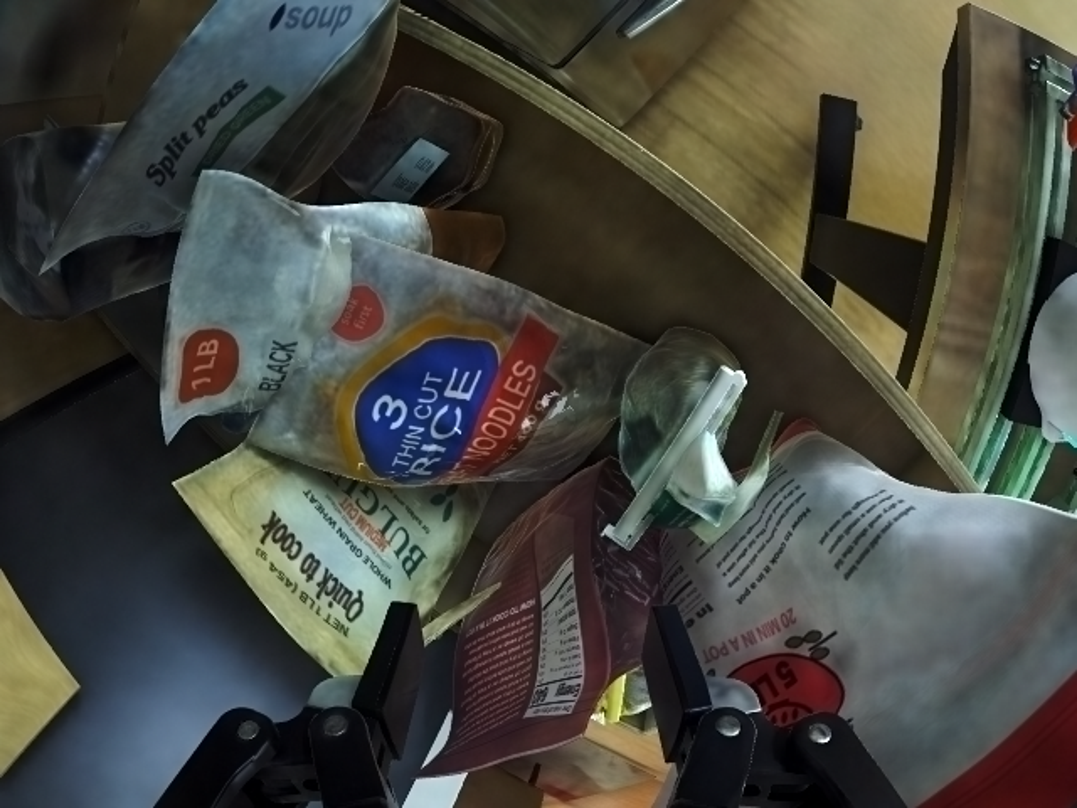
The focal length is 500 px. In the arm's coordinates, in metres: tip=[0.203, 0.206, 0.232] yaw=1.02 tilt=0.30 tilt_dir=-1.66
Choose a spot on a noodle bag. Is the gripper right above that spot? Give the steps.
Noodle bag: pixel (391, 367)
Going straight down, the gripper lands at: (620, 372)
Error right in the picture ≈ -0.099 m
Error up in the picture ≈ 0.026 m
Picture right, in the arm's axes = (cos(yaw), sin(yaw)) = (cos(1.02), sin(1.02)) = (0.523, 0.852)
Picture up, in the arm's axes = (-sin(yaw), cos(yaw)) = (-0.852, 0.523)
Move = error right × picture right + error up × picture up = -0.099 × (0.523, 0.852) + 0.026 × (-0.852, 0.523) = (-0.074, -0.071) m
Goal = tip + move = (0.203, 0.206) + (-0.074, -0.071) = (0.129, 0.135) m
Distance to move = √((-0.074)² + (-0.071)²) = 0.103 m
Lined up (within 0.02 m)? 0.103 ≥ 0.02, so no
